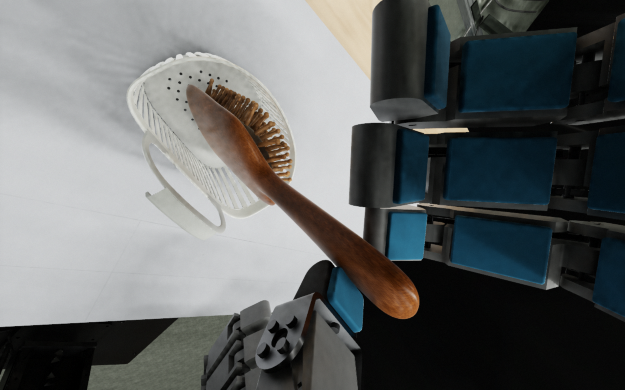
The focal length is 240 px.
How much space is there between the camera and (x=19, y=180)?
0.696 ft

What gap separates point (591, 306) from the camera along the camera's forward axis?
90.6 cm

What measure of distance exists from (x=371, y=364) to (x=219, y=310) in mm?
1346

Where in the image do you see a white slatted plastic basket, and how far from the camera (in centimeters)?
(168, 108), 22.6 centimeters

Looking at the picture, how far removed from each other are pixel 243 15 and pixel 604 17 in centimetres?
170.6

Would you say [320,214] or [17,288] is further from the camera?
[17,288]

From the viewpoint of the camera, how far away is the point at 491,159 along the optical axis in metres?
0.080

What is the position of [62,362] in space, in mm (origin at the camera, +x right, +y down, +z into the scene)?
(-616, 413, 584)

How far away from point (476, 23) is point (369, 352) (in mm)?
1799

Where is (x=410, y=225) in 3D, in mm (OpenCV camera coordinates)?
(44, 14, 107)

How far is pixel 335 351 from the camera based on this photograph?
0.079 meters

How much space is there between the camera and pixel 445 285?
128.3 cm

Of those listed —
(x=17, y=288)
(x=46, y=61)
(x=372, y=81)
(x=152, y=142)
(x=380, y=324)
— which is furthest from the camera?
(x=380, y=324)

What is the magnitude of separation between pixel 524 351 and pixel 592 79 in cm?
141.7

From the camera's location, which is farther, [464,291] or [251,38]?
[464,291]

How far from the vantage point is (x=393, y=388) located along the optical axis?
4.291 feet

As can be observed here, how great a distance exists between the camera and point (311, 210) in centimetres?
11.5

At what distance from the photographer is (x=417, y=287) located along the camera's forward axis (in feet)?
4.514

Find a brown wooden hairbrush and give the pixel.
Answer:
(235, 149)
